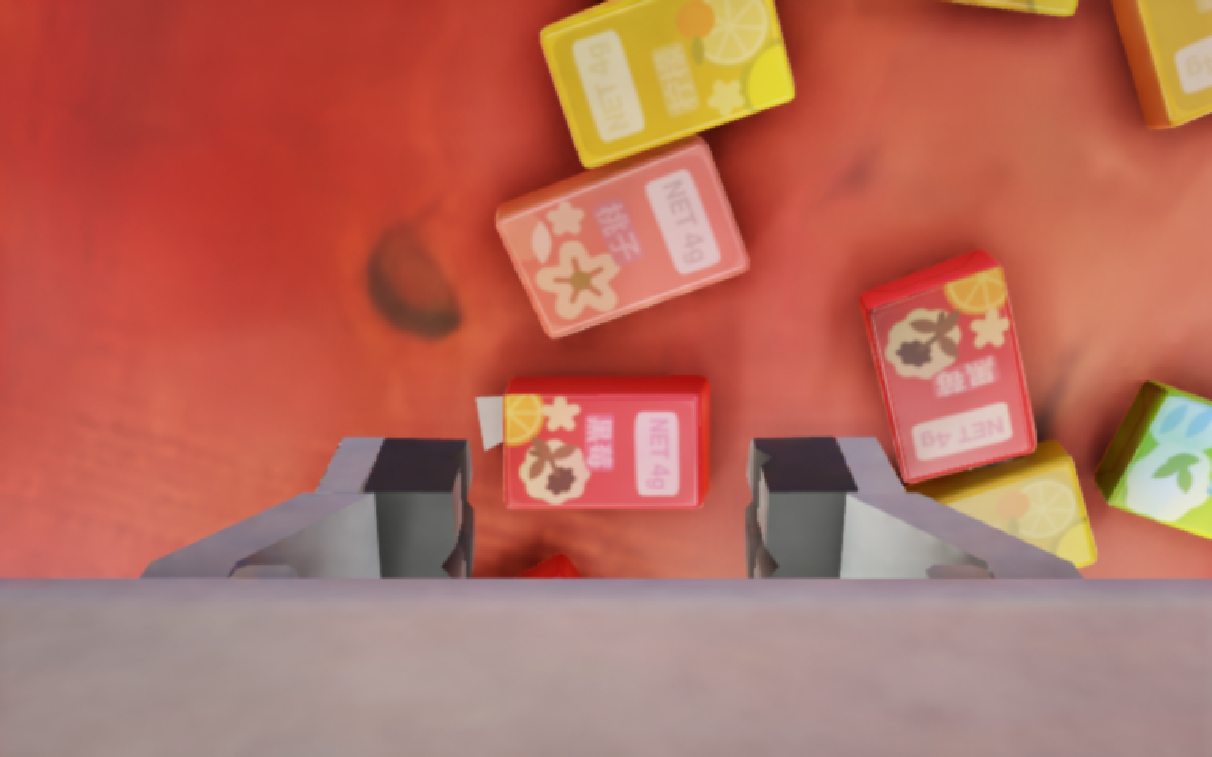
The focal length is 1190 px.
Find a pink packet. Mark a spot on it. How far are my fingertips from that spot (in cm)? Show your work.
Where the fingertips would meet: at (609, 487), depth ≈ 14.5 cm
Pink packet: at (654, 223), depth ≈ 13.7 cm
Forward = object depth − fingertip depth = 13.7 − 14.5 = -0.8 cm
Right of the fingertips ≈ 0.5 cm
Down from the fingertips ≈ -3.1 cm
Straight-line distance = √(forward² + right² + down²) = √((-0.8)² + 0.5² + (-3.1)²) = 3.2 cm
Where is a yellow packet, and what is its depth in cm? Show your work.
Position in the image: (668, 68)
Edges: (558, 98), (779, 24)
Size in the image = √((779 − 558)² + (98 − 24)²) = 233 px
Actual size ≈ 2.5 cm
Distance = focal length × actual size / size in the image = 1190 × 2.5 / 233 = 12.8 cm
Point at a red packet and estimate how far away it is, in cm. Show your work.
Position in the image: (613, 461)
Edges: (482, 442), (708, 442)
Size in the image = 708 − 482 = 226 px
Actual size ≈ 2.9 cm
Distance = focal length × actual size / size in the image = 1190 × 2.9 / 226 = 15.3 cm
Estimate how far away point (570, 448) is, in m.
0.147
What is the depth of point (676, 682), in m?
0.078
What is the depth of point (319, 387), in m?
0.152
